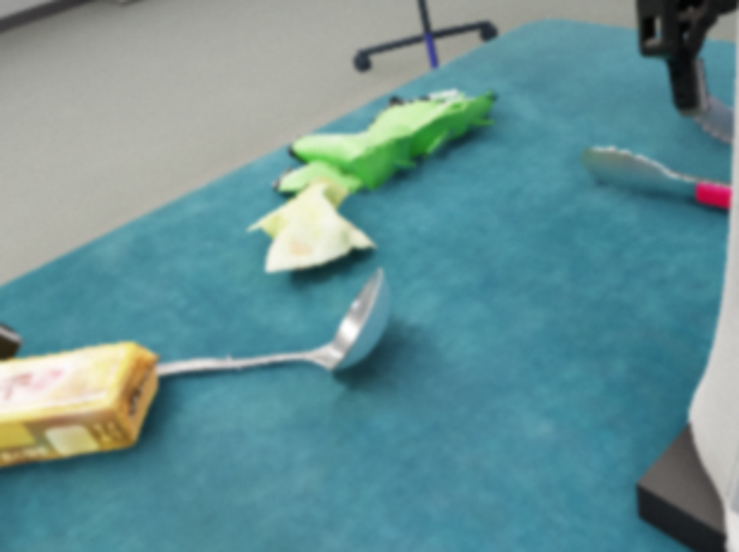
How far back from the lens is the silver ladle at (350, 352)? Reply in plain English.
From the lens, the silver ladle at (350, 352) is about 46.3 cm away.

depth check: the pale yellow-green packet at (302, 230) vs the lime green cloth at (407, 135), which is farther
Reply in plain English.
From the camera's viewpoint, the farther of the pale yellow-green packet at (302, 230) and the lime green cloth at (407, 135) is the lime green cloth.

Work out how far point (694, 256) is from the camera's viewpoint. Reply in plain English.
From the viewpoint of this photo, point (694, 256) is 50.2 cm away.

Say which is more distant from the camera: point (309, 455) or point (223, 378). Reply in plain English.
Of point (309, 455) and point (223, 378), the more distant from the viewpoint is point (223, 378).

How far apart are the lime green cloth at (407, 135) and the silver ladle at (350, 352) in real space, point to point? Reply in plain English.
The 3D distance between the lime green cloth at (407, 135) and the silver ladle at (350, 352) comes to 28.8 cm.

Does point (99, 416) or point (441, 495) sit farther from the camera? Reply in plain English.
Of point (99, 416) and point (441, 495), the more distant from the viewpoint is point (99, 416).

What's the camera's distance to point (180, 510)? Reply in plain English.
Along the camera's viewing axis, point (180, 510) is 44.0 cm out.

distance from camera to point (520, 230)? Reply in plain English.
The distance from the camera to point (520, 230) comes out to 58.1 cm.

